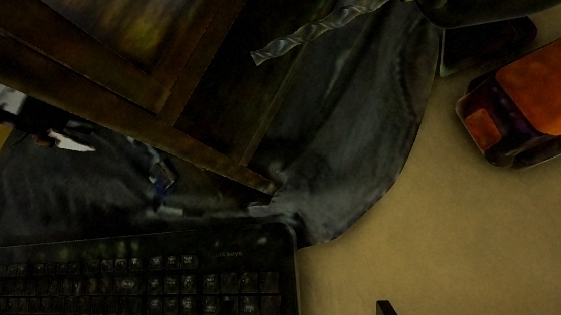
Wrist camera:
Does the camera see the point at 56,88 at a greater distance than the point at 66,289?
a: Yes b: No
Answer: b
How far off is the point at 404,37 from whoever took this picture?
a: 0.25 m b: 0.15 m
Answer: a
the camera and the point at 505,188 less than 0.1 m apart?
a: Yes b: No
Answer: b
Length of the straight line joining the point at 404,37 and the point at 86,37?
a: 0.06 m b: 0.25 m c: 0.12 m
Answer: b
